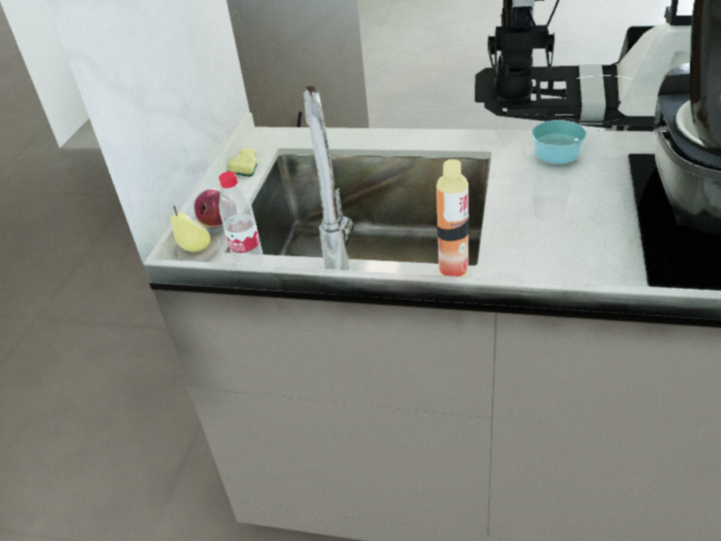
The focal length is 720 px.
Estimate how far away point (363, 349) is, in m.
1.35
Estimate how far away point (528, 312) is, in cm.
120.4
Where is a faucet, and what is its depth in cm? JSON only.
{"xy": [338, 236], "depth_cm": 124.9}
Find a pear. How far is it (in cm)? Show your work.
Location: (186, 230)
Edge pixels: (170, 220), (206, 247)
Span in the image = √((206 − 170)² + (247 − 220)²) = 45 px
True span ≈ 8.5 cm
Distance = focal length × true span / span in the image = 720 × 8.5 / 45 = 136.0 cm
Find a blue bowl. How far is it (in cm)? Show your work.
Location: (544, 136)
Edge pixels: (533, 141), (583, 141)
Span in the image = 583 − 533 = 50 px
True span ≈ 10.0 cm
Distance = focal length × true span / span in the image = 720 × 10.0 / 50 = 144.0 cm
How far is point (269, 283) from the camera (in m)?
1.30
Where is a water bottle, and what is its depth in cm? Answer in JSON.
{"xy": [238, 233], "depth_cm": 129.0}
